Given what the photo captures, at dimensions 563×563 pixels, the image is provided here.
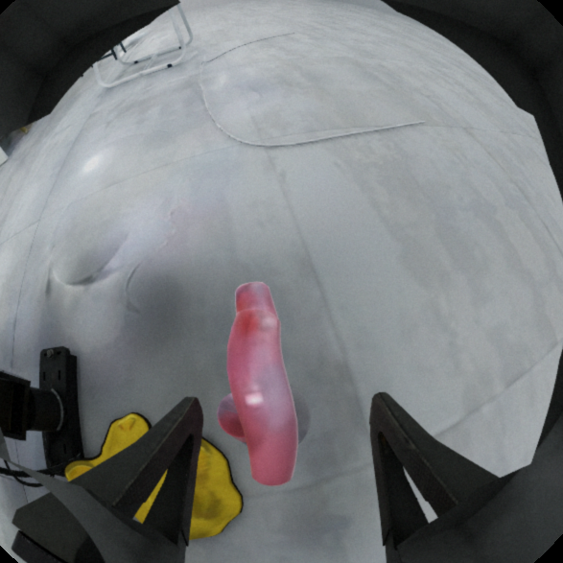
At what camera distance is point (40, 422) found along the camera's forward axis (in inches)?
7.90

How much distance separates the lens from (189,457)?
78mm

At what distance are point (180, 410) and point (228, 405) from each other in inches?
0.96

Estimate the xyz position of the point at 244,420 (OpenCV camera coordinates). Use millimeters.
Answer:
(-13, 48, 82)

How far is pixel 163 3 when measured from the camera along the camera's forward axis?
0.008m

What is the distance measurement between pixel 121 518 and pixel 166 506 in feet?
0.30

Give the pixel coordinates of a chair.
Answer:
(179, 35)

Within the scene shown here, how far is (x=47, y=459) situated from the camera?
213 mm

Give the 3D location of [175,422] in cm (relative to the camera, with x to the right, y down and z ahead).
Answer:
(-3.5, 4.6, 7.3)

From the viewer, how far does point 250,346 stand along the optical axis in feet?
0.29

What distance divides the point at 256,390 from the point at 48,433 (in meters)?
0.39

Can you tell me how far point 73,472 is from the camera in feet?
0.67

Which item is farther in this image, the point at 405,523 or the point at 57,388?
the point at 57,388

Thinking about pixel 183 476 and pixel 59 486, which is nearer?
pixel 59 486

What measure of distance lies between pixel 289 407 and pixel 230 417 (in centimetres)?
3.0

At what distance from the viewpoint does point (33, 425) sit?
0.19 m

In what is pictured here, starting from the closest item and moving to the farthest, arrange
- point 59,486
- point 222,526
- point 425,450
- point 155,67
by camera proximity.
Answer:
point 59,486
point 425,450
point 222,526
point 155,67

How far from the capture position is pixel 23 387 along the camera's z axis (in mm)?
195
